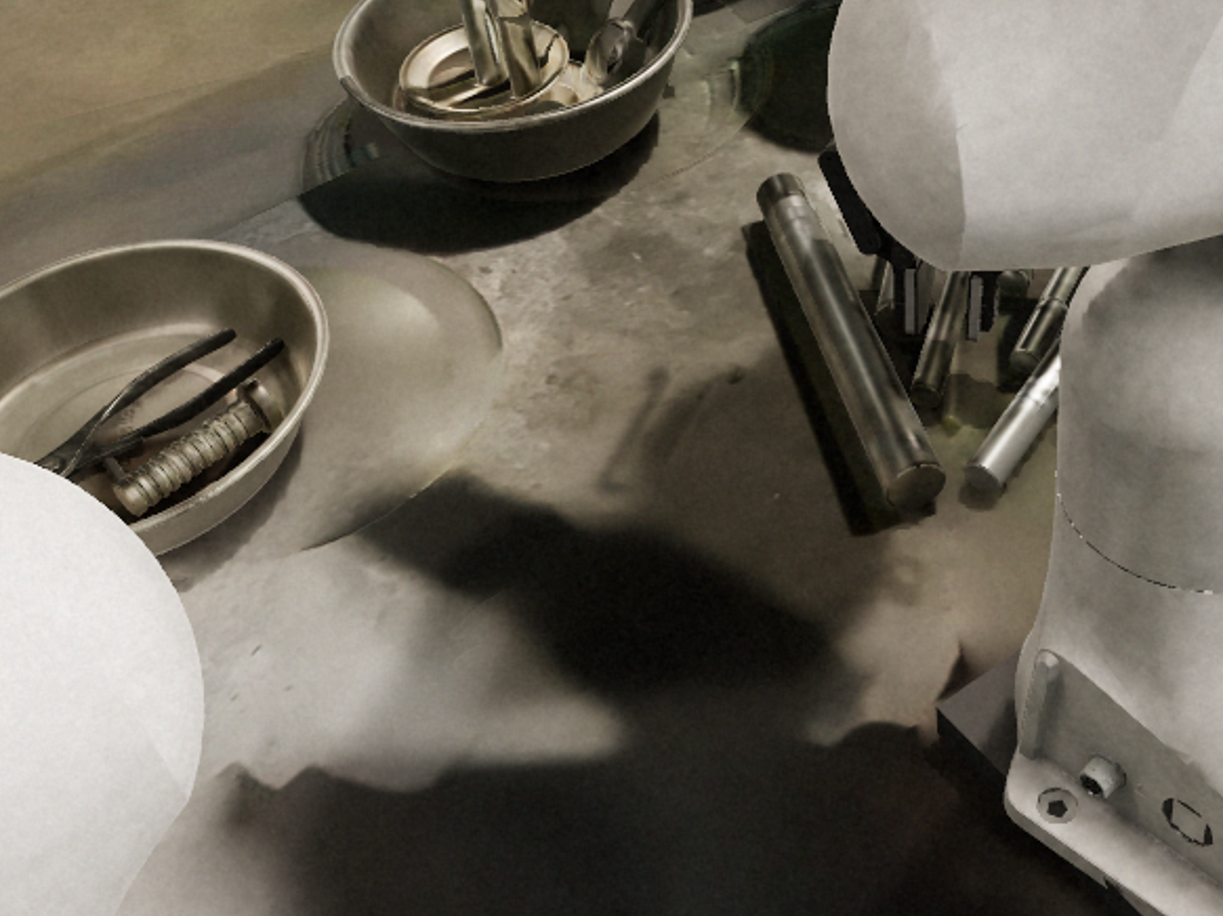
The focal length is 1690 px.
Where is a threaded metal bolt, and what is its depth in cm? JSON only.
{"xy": [223, 438], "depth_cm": 87.8}
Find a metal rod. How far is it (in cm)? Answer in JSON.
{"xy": [957, 303], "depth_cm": 92.1}
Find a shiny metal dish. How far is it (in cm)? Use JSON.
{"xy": [444, 57], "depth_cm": 111.5}
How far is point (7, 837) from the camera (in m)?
0.316
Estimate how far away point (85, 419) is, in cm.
92.1
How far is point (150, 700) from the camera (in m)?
0.336
